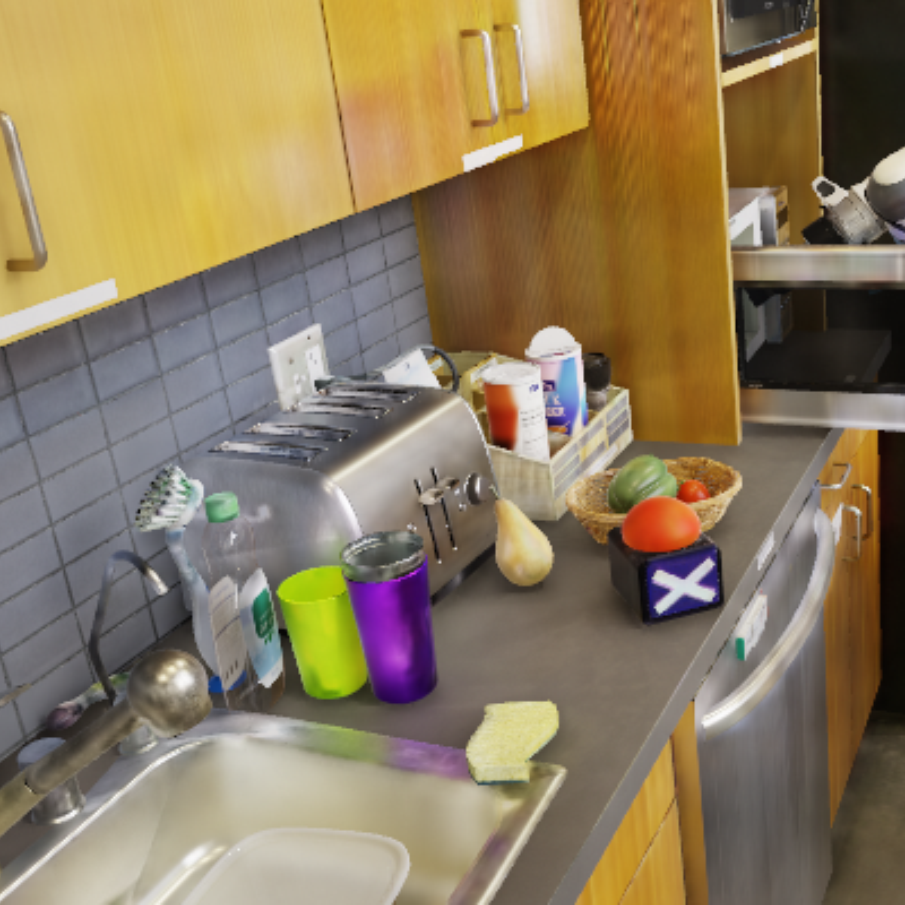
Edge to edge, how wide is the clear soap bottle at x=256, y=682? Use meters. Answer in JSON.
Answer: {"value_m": 0.07}
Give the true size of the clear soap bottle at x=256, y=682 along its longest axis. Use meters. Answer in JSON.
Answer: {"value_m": 0.20}
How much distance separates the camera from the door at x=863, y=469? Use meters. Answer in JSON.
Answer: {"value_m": 2.25}
